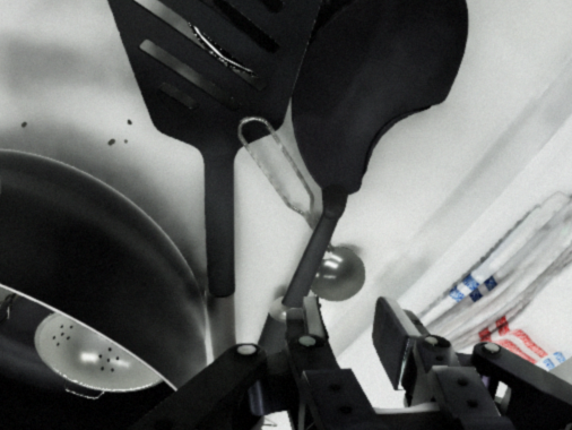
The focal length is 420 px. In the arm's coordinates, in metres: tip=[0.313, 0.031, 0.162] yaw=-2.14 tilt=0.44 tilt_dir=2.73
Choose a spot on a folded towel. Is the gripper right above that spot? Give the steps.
Folded towel: at (531, 312)
Where the gripper would land: (320, 217)
Gap right in the image ~ 0.150 m
Gap up in the image ~ -0.057 m
Image right, in the arm's axes = (cos(yaw), sin(yaw)) = (cos(-2.14), sin(-2.14)) = (-0.539, -0.842)
Image up, in the arm's axes = (-sin(yaw), cos(yaw)) = (0.842, -0.539)
Move = gap right * image right + gap up * image up = 0.150 * (-0.539, -0.842) + (-0.057) * (0.842, -0.539) = (-0.129, -0.096) m
Target = tip + move = (0.313, 0.031) + (-0.129, -0.096) = (0.184, -0.065) m
Length of the move = sqrt((-0.129)**2 + (-0.096)**2) = 0.161 m
Lined up (within 0.02 m)? 0.161 >= 0.02, so no
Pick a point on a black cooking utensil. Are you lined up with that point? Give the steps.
Black cooking utensil: at (392, 66)
Where the gripper would land: (320, 217)
Gap right in the image ~ 0.030 m
Gap up in the image ~ 0.079 m
Image right, in the arm's axes = (cos(yaw), sin(yaw)) = (cos(-2.14), sin(-2.14)) = (-0.539, -0.842)
Image up, in the arm's axes = (-sin(yaw), cos(yaw)) = (0.842, -0.539)
Move = gap right * image right + gap up * image up = 0.030 * (-0.539, -0.842) + 0.079 * (0.842, -0.539) = (0.050, -0.068) m
Target = tip + move = (0.313, 0.031) + (0.050, -0.068) = (0.363, -0.037) m
Length of the move = sqrt(0.050**2 + (-0.068)**2) = 0.084 m
Lined up (within 0.02 m)? 0.084 >= 0.02, so no
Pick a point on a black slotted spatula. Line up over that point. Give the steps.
Black slotted spatula: at (184, 123)
Where the gripper would land: (320, 217)
Gap right in the image ~ -0.068 m
Gap up in the image ~ 0.048 m
Image right, in the arm's axes = (cos(yaw), sin(yaw)) = (cos(-2.14), sin(-2.14)) = (-0.539, -0.842)
Image up, in the arm's axes = (-sin(yaw), cos(yaw)) = (0.842, -0.539)
Move = gap right * image right + gap up * image up = -0.068 * (-0.539, -0.842) + 0.048 * (0.842, -0.539) = (0.077, 0.031) m
Target = tip + move = (0.313, 0.031) + (0.077, 0.031) = (0.390, 0.062) m
Length of the move = sqrt(0.077**2 + 0.031**2) = 0.083 m
Lined up before the move (within 0.02 m)? 0.083 >= 0.02, so no
